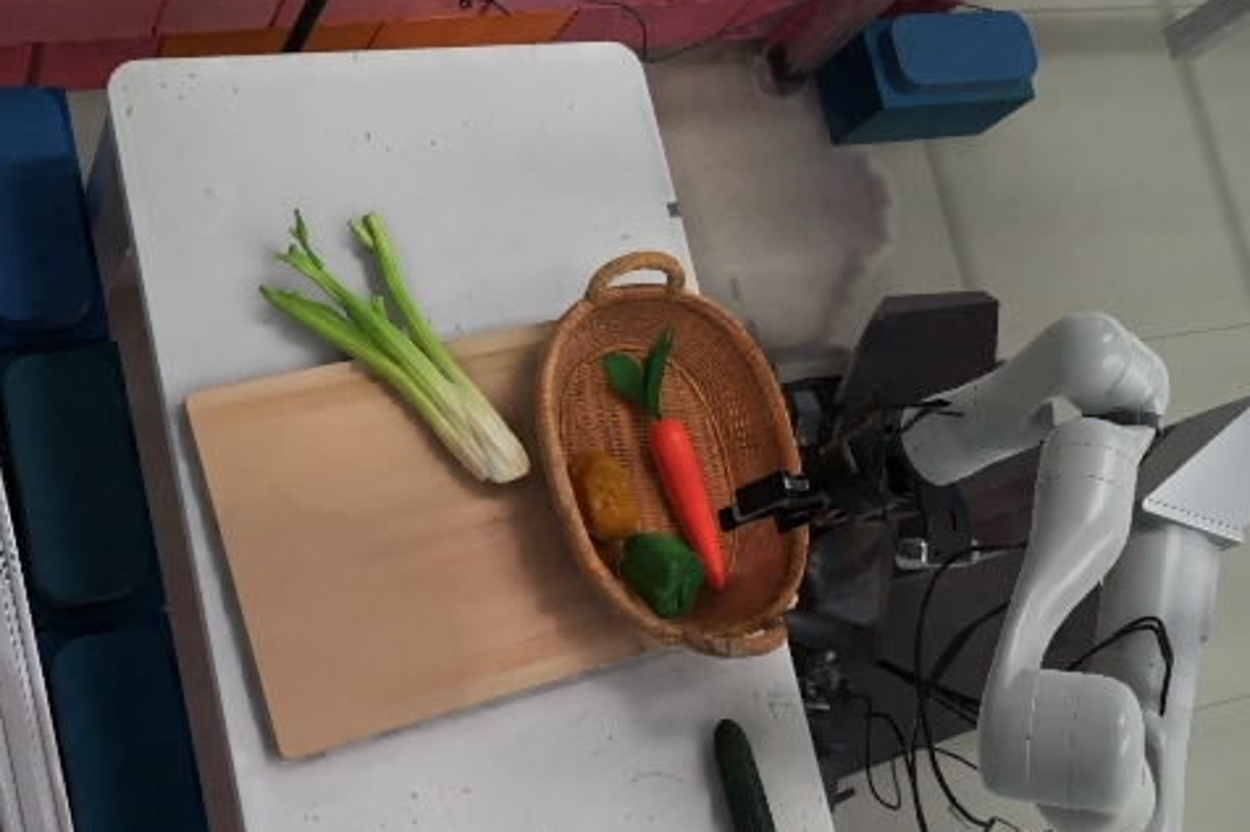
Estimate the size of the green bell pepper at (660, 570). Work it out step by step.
Physical span ≈ 9.0 cm
Opposite edges: (627, 538), (693, 603)
Span in the image = √((693 − 627)² + (603 − 538)²) = 93 px
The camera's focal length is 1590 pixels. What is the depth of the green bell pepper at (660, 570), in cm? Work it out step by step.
Depth = focal length × physical span / span in the image = 1590 × 9.0 / 93 = 153.9 cm
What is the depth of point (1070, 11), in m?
2.82
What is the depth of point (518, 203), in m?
1.69
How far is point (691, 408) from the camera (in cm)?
166.8
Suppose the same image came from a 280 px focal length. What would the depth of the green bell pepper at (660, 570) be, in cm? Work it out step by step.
Depth = focal length × physical span / span in the image = 280 × 9.0 / 93 = 27.1 cm
